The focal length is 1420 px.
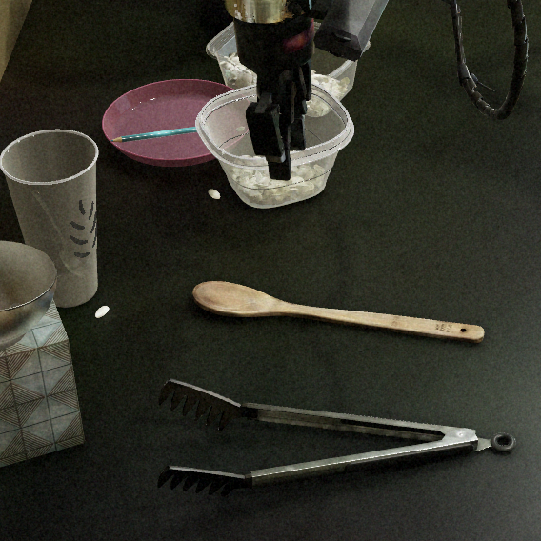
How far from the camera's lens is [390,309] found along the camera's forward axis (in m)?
1.47

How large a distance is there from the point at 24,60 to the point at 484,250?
0.72 metres

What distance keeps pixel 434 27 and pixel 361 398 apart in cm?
74.9

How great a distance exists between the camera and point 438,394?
53.70 inches

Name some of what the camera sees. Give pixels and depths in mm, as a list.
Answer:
- blue pencil (120,140): 1701 mm
- wooden spoon (214,293): 1486 mm
- tall cup (52,210): 1393 mm

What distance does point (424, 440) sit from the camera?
1.31 m

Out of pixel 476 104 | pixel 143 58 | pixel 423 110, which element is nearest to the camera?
pixel 476 104

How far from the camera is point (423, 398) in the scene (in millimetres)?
1361

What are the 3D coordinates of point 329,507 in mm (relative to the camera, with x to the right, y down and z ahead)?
(52, 209, 1255)

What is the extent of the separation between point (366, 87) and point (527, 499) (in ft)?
2.38

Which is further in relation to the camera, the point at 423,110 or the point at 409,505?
the point at 423,110

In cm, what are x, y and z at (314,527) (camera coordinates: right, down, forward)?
(3.8, 22.3, 123.7)

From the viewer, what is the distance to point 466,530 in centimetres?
122.7

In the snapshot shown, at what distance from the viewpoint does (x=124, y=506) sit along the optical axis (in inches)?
49.77

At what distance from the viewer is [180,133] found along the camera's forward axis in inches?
68.06

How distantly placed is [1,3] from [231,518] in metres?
0.90

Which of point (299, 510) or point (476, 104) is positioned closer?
point (299, 510)

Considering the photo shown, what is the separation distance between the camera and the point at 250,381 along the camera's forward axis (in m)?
1.39
